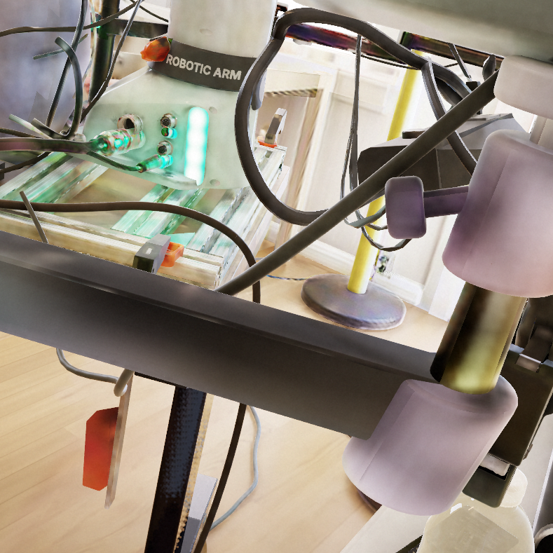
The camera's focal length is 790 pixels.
Of point (333,223) and point (188,519), the more distant from the viewpoint is point (188,519).
In camera coordinates, point (411,155) has a depth of 19.4 cm.
Comparing how far point (34,542) and point (6,84) are from the camera, the farther is point (34,542).
Looking through the camera, point (469,285) is about 18.8 cm away.
